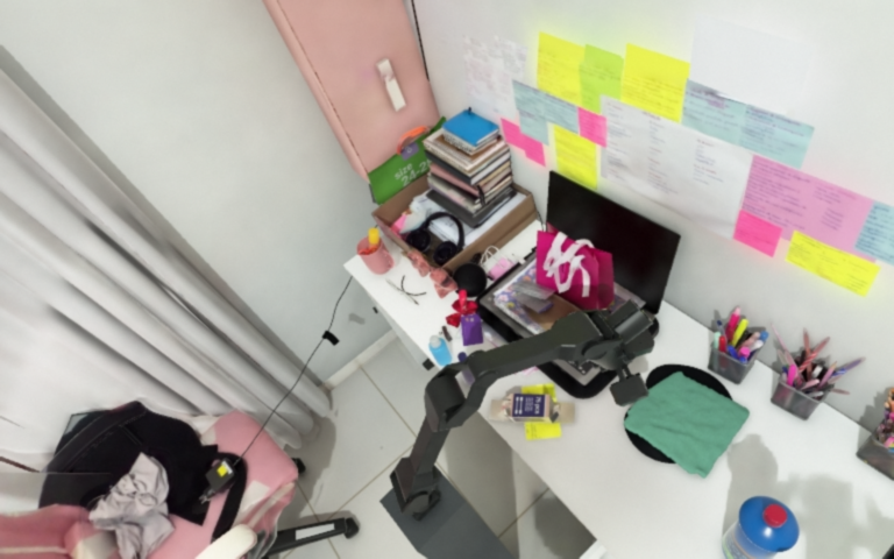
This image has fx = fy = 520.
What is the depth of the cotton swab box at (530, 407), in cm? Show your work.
Physical size ≈ 19.1 cm
Opposite edges: (490, 407), (575, 409)
Apparent size = √((575 − 490)² + (409 − 407)²) = 85 px
Depth = focal length × physical size ÷ apparent size = 520 × 19.1 ÷ 85 = 116.8 cm
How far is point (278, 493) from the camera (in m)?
1.51
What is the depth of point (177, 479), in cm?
158.4
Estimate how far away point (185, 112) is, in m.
1.34
